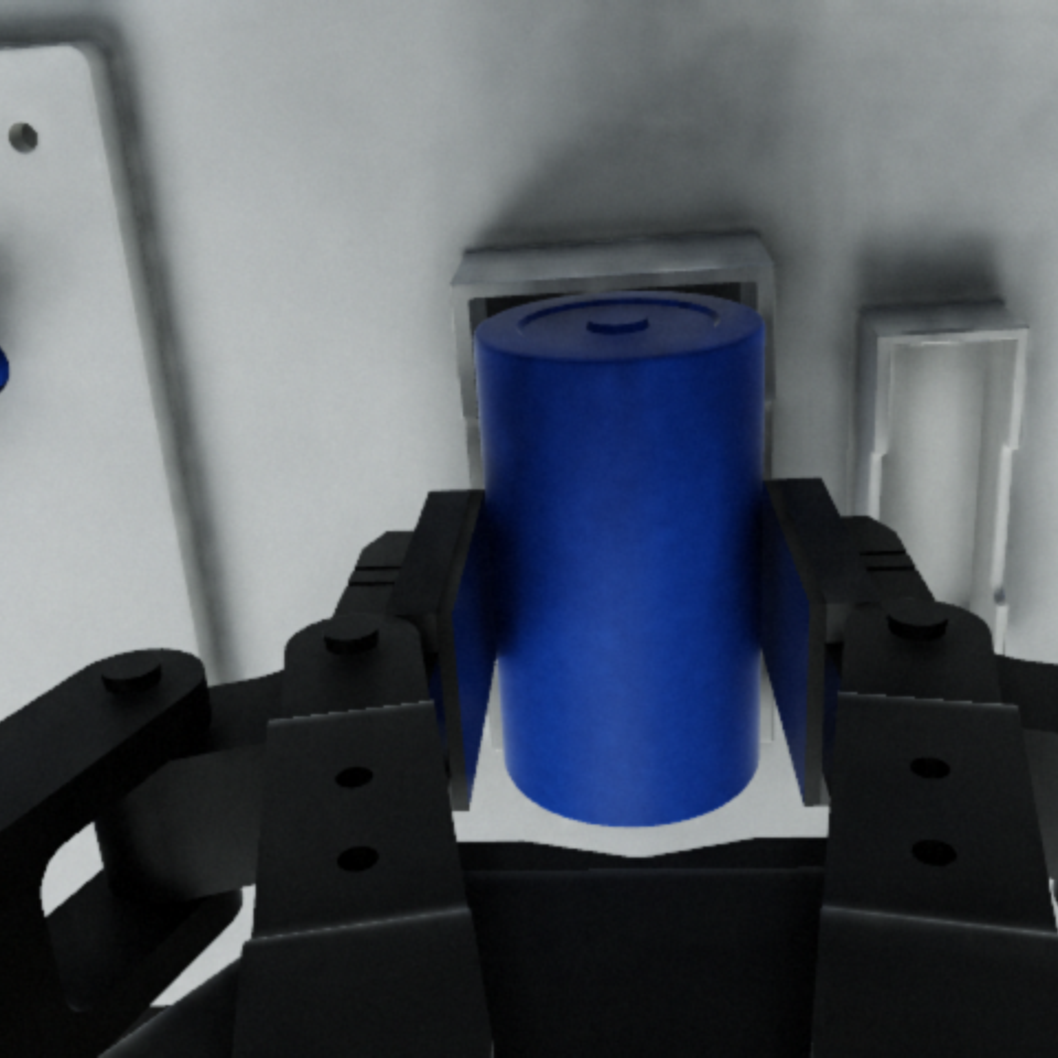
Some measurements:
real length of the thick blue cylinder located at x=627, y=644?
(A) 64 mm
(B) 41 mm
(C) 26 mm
(A)
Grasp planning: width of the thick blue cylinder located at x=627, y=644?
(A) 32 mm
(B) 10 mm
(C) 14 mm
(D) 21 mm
(A)
